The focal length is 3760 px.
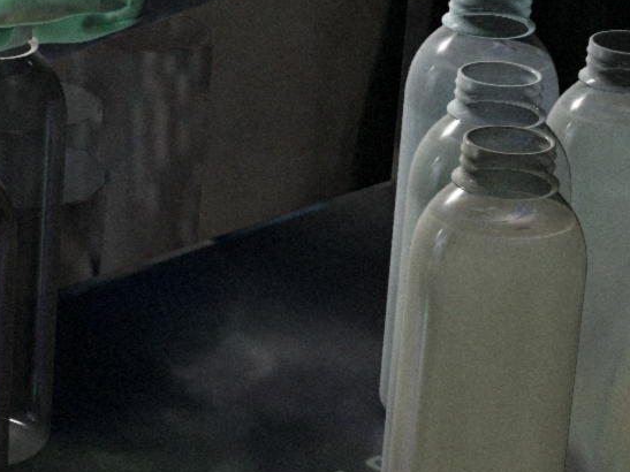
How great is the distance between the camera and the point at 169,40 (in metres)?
2.26

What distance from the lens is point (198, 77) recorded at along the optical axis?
7.247 feet

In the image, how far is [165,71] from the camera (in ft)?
7.19

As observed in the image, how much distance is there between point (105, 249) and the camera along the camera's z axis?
7.311ft

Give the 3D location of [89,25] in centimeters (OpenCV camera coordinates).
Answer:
(-9.8, -9.1, 163.1)

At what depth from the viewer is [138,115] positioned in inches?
86.48

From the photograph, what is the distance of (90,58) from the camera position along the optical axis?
7.196ft

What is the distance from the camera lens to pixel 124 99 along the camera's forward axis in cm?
219.3

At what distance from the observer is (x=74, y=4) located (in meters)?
1.53

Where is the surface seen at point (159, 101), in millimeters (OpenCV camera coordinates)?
(-91, -78, 2196)

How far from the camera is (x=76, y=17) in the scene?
1.61 meters

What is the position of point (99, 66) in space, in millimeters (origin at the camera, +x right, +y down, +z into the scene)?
(-126, -99, 2191)
